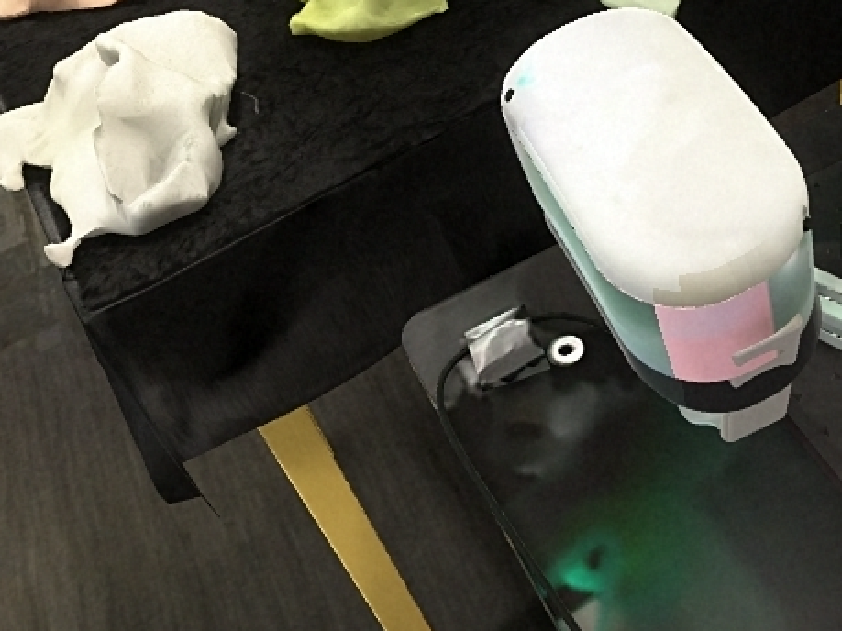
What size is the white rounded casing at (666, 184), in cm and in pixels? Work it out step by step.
Actual size ≈ 18.4 cm
Edge pixels: (570, 22), (790, 392)
Size in pixels = √((790 - 570)² + (392 - 22)²) = 430 px
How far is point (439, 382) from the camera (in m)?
0.631
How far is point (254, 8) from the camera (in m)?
0.897
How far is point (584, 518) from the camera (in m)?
0.561
